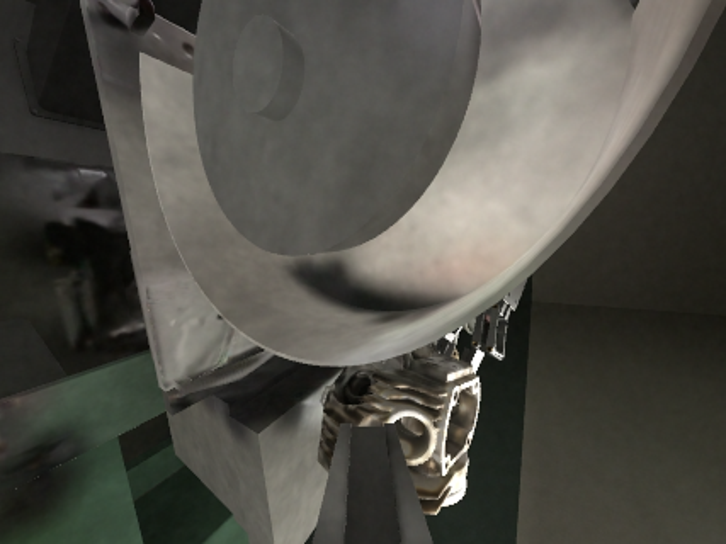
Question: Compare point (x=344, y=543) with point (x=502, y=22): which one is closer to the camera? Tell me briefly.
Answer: The nearer to the camera, of point (x=344, y=543) and point (x=502, y=22), is point (x=344, y=543).

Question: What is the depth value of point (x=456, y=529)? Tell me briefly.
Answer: In this image, the depth of point (x=456, y=529) is roughly 85.1 cm.

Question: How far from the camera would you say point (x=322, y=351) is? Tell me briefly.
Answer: In camera coordinates, point (x=322, y=351) has a depth of 10.0 cm.

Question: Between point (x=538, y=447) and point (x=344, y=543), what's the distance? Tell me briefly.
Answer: The distance separating point (x=538, y=447) and point (x=344, y=543) is roughly 150.6 cm.

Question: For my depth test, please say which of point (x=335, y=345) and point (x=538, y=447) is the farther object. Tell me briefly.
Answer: When point (x=335, y=345) and point (x=538, y=447) are compared by camera distance, the farther is point (x=538, y=447).

